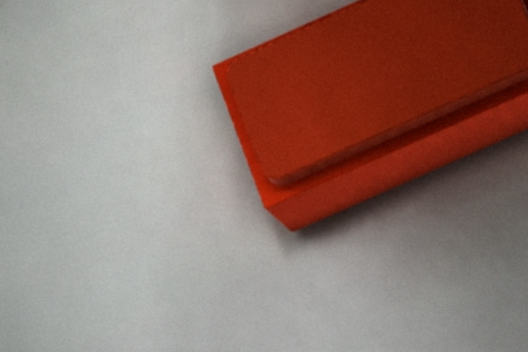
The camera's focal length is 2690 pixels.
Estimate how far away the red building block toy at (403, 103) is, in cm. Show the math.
True size: about 3.7 cm
Edge pixels: (358, 1), (433, 170)
Size in the image = sqrt((433 - 358)^2 + (170 - 1)^2) = 185 px
Distance from the camera = focal length * true size / size in the image = 2690 * 3.7 / 185 = 53.8 cm
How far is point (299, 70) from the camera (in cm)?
51.9
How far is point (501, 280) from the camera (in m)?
0.523
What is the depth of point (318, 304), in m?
0.531
